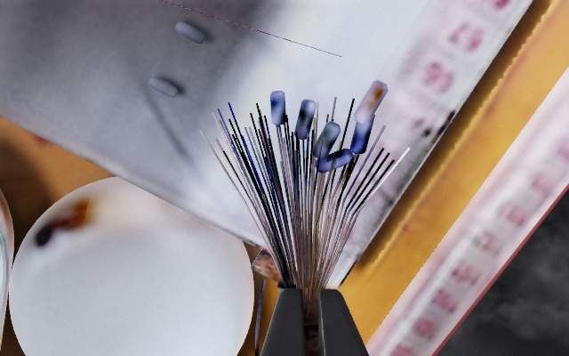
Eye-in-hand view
Query: So how far away from us is point column 219, row 252 in this picture? Answer in inches. Digits only.
Result: 5.9
Query: Taking 3 in as the threshold, is the grey bead @ column 166, row 87 beyond it from the camera? Answer yes or no.
Result: Yes.
Query: Give the 3D distance separating the grey bead @ column 166, row 87 and point column 215, row 161. Answer in inches. Digits only.
Result: 0.8
Query: For this image, determine the depth of point column 192, row 32. Answer in inches. Digits only.
Result: 5.1
Query: Find the distance between point column 221, row 51 and the camera. Answer in inches. Digits only.
Result: 5.3
Query: Is point column 36, row 236 nearer than 12 in to the camera or not? Answer yes or no.
Result: Yes.
Query: Taking 10 in as the threshold, is point column 228, row 248 beyond it from the camera? Answer yes or no.
Result: No.
